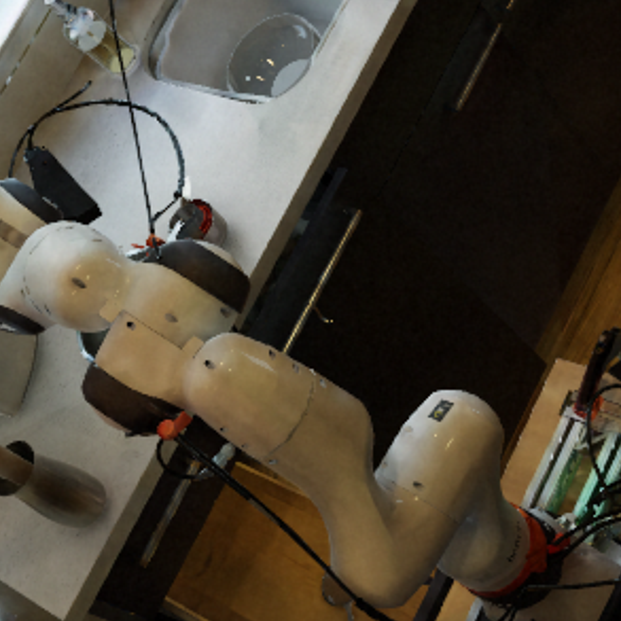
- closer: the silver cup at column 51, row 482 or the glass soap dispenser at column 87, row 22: silver cup
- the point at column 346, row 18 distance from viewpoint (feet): 7.5
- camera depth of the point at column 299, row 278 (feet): 7.2
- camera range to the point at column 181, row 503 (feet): 7.2
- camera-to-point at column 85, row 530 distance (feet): 6.9
